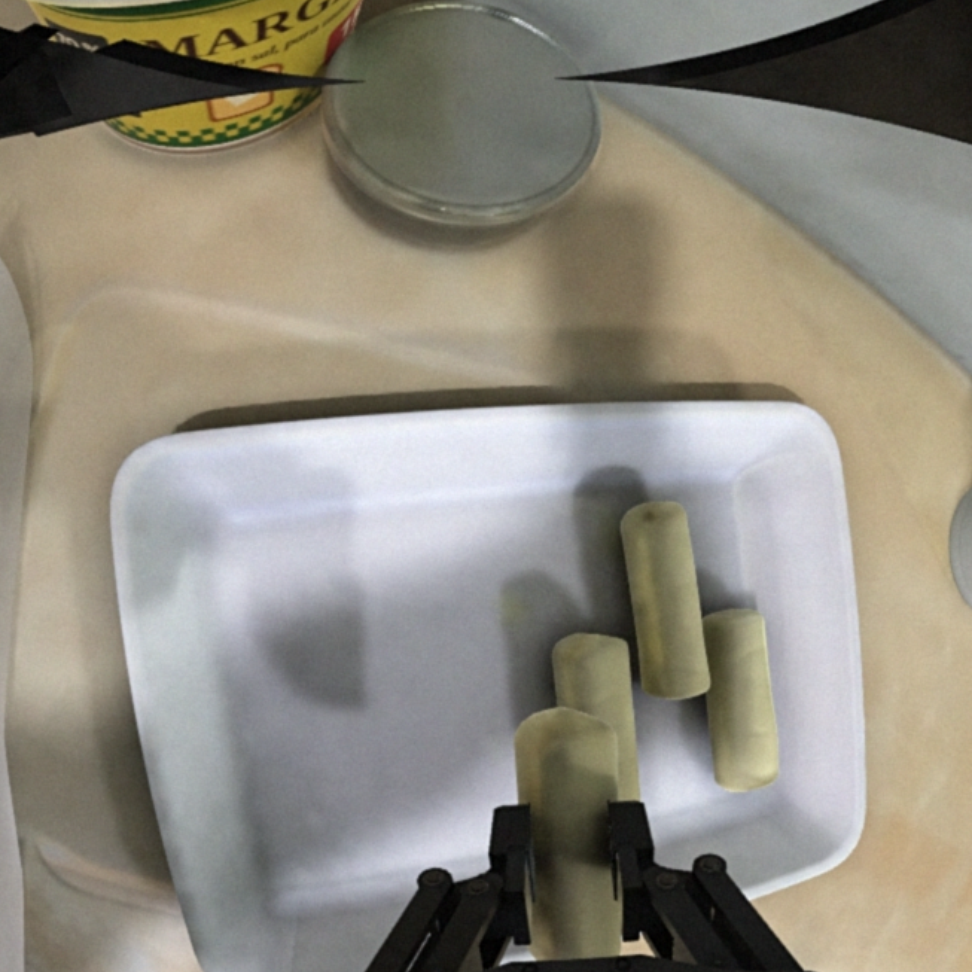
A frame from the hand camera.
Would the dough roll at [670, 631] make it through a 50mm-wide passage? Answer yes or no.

Yes.

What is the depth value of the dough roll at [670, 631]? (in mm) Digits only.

233

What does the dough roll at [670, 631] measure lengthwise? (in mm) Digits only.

65

